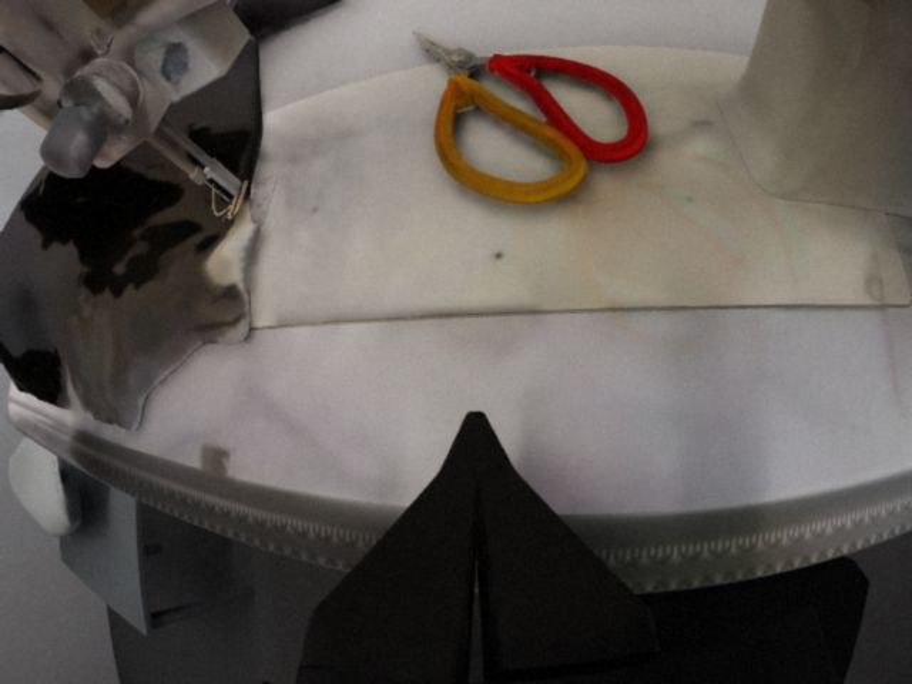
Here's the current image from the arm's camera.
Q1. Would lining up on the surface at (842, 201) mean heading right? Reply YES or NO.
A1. YES

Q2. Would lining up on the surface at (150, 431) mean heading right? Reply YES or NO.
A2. NO

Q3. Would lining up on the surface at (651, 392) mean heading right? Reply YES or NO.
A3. YES

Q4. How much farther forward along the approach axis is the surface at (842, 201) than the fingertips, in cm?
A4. 6.8 centimeters

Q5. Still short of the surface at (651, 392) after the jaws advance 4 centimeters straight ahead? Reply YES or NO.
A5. NO

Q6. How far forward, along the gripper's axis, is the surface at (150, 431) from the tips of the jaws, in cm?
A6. 4.8 centimeters

